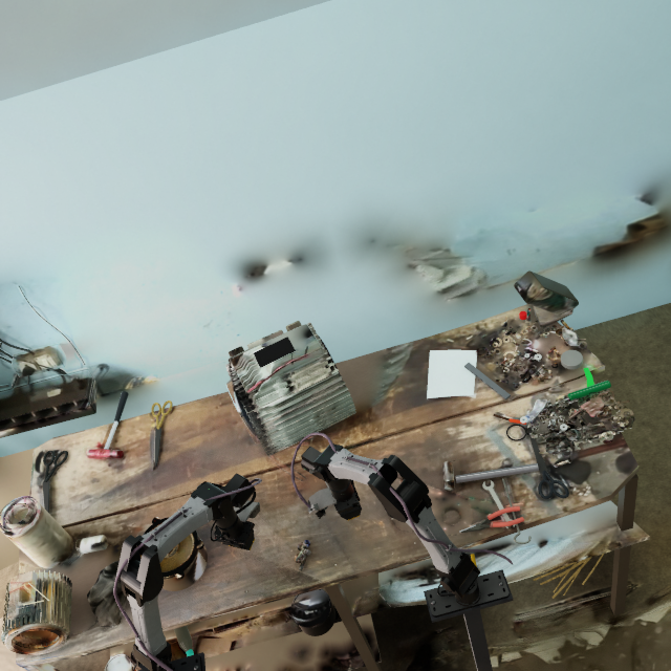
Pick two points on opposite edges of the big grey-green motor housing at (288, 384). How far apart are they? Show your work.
Actual span ≈ 31.3 cm
Endpoints: (237, 410), (334, 361)
Span in the image = √((334 − 237)² + (410 − 361)²) = 109 px
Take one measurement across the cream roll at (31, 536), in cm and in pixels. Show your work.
Actual span ≈ 11.9 cm
Endpoints: (20, 548), (51, 517)
Span in the image = √((51 − 20)² + (548 − 517)²) = 44 px
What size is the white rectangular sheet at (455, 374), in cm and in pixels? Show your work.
Actual span ≈ 13.7 cm
Endpoints: (429, 374), (472, 374)
Span in the image = 472 − 429 = 43 px
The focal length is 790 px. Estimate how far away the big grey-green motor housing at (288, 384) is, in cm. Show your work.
Depth = focal length × actual span / span in the image = 790 × 31.3 / 109 = 226.9 cm
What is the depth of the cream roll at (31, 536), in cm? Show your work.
Depth = focal length × actual span / span in the image = 790 × 11.9 / 44 = 213.7 cm
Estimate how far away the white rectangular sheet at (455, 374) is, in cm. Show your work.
Depth = focal length × actual span / span in the image = 790 × 13.7 / 43 = 251.7 cm
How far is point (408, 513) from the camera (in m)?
1.766
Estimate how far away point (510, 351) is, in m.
2.500
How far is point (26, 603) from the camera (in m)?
2.066
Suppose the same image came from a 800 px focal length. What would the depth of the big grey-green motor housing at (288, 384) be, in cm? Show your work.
Depth = focal length × actual span / span in the image = 800 × 31.3 / 109 = 229.7 cm
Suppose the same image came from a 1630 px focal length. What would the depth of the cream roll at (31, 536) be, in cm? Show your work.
Depth = focal length × actual span / span in the image = 1630 × 11.9 / 44 = 440.8 cm
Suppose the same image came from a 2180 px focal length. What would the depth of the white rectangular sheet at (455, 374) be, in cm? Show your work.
Depth = focal length × actual span / span in the image = 2180 × 13.7 / 43 = 694.6 cm
